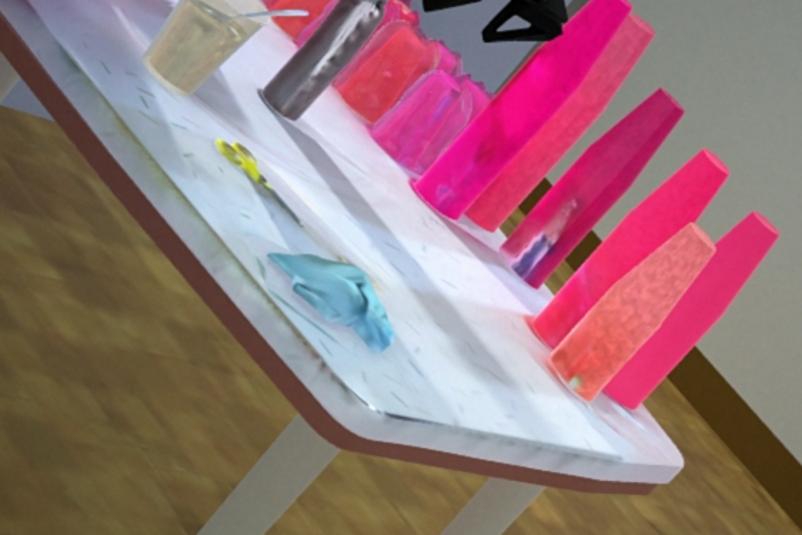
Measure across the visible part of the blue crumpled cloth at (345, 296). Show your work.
Actual span ≈ 13.3 cm
Edges: (297, 254), (393, 337)
Span in the image = √((393 - 297)² + (337 - 254)²) = 127 px
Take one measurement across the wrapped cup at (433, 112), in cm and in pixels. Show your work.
Actual span ≈ 13.5 cm
Edges: (391, 158), (461, 84)
Span in the image = √((461 - 391)² + (158 - 84)²) = 102 px
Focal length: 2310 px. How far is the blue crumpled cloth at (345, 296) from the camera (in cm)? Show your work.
Distance = focal length × actual span / span in the image = 2310 × 13.3 / 127 = 241.9 cm
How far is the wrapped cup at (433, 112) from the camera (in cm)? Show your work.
Distance = focal length × actual span / span in the image = 2310 × 13.5 / 102 = 305.7 cm
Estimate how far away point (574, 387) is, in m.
2.707
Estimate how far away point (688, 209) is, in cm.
273.0
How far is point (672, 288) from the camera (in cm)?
267.3
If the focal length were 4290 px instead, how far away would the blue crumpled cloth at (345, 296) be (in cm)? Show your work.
Distance = focal length × actual span / span in the image = 4290 × 13.3 / 127 = 449.3 cm
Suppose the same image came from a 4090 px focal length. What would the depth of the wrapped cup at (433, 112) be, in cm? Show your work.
Distance = focal length × actual span / span in the image = 4090 × 13.5 / 102 = 541.3 cm
